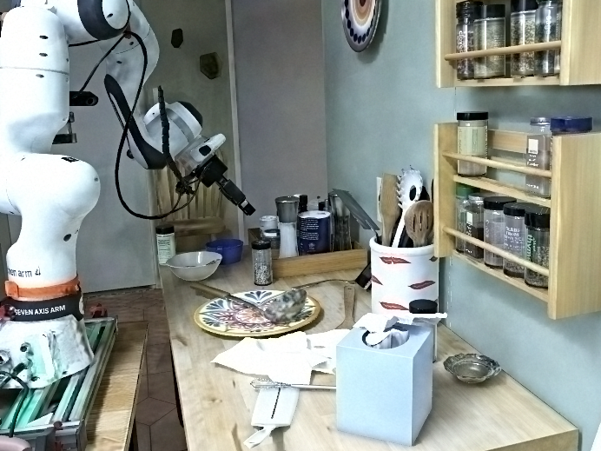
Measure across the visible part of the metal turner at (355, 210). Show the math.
Actual size ≈ 13.5 cm
Endpoints: (338, 189), (378, 237)
Size in the image = √((378 − 338)² + (237 − 189)²) = 62 px
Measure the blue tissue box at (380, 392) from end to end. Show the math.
Actual size ≈ 17.3 cm
Endpoints: (372, 437), (395, 315)
Size in the image = √((395 − 372)² + (437 − 315)²) = 124 px
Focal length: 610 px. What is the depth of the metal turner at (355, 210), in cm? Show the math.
Distance = focal length × actual size / size in the image = 610 × 13.5 / 62 = 132.8 cm
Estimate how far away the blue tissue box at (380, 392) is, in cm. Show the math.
Distance = focal length × actual size / size in the image = 610 × 17.3 / 124 = 85.1 cm
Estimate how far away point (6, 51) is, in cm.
99.4
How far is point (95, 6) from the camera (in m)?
1.039
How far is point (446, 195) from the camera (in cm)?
103.9
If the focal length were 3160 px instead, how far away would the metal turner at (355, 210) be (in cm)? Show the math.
Distance = focal length × actual size / size in the image = 3160 × 13.5 / 62 = 688.1 cm
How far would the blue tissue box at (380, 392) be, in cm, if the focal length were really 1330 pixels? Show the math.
Distance = focal length × actual size / size in the image = 1330 × 17.3 / 124 = 185.6 cm
